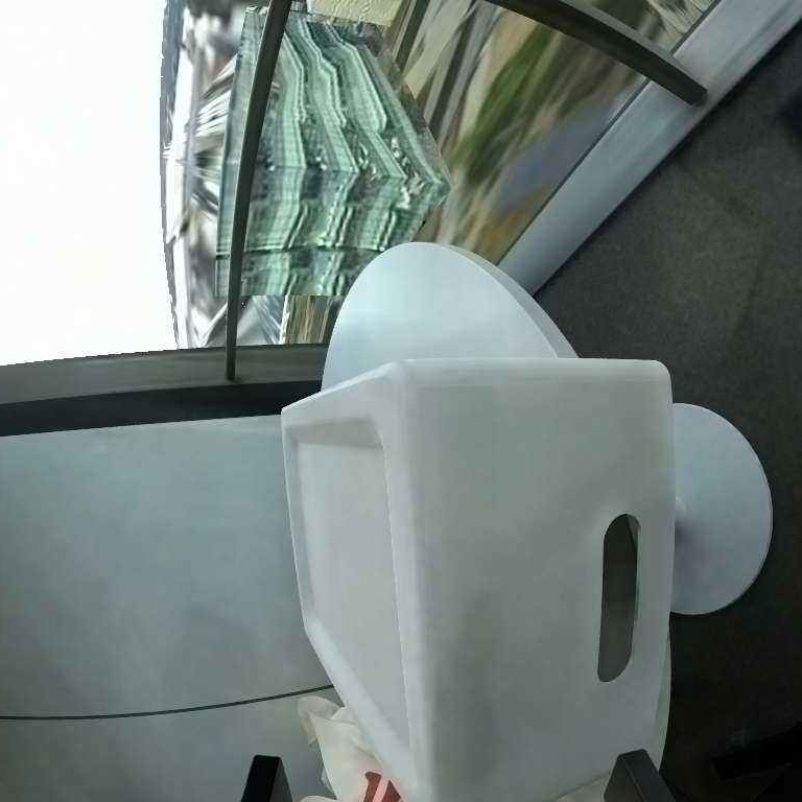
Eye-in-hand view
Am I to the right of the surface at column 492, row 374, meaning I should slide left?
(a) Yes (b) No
b
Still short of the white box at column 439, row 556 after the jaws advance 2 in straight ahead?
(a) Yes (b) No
a
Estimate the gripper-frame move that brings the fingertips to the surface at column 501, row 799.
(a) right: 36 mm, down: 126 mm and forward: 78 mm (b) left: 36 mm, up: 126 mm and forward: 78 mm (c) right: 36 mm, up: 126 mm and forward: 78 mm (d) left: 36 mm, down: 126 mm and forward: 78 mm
a
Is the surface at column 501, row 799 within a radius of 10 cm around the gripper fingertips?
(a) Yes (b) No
b
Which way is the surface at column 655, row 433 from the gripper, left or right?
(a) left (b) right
b
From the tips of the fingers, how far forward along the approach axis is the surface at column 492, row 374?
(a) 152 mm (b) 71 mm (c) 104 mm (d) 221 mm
c
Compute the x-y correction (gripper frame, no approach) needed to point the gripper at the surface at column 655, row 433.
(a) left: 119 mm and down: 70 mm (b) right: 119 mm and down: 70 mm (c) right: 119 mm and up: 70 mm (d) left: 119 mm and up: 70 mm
c
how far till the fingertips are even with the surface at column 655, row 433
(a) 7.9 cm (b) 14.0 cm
b
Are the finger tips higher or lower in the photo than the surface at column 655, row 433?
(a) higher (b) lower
b
